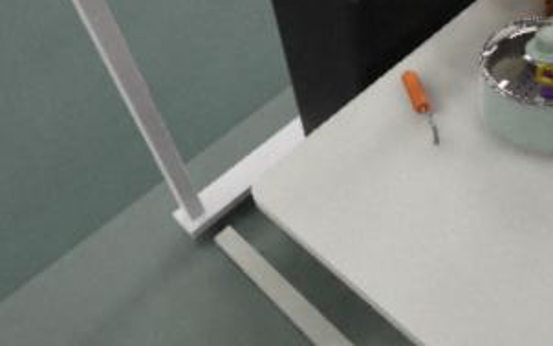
- please estimate depth for the green pot near (533,136)
Options: 1.7 ft | 2.7 ft
- 2.7 ft
- which is nearer, the clear glass pot lid near (542,43) or the point at (198,337)
Options: the point at (198,337) | the clear glass pot lid near (542,43)
- the clear glass pot lid near (542,43)
- Could you check which is nearer to the camera, the hook near (418,99) or the point at (449,262)?
Options: the point at (449,262) | the hook near (418,99)
- the point at (449,262)
- For the point at (336,30) and the point at (315,299), whose distance to the camera is larger?
Options: the point at (336,30) | the point at (315,299)
- the point at (315,299)
- how far is the green pot near (533,136) from the clear glass pot lid near (542,43) in real life
Options: 0.4 ft | 0.7 ft
- 0.4 ft
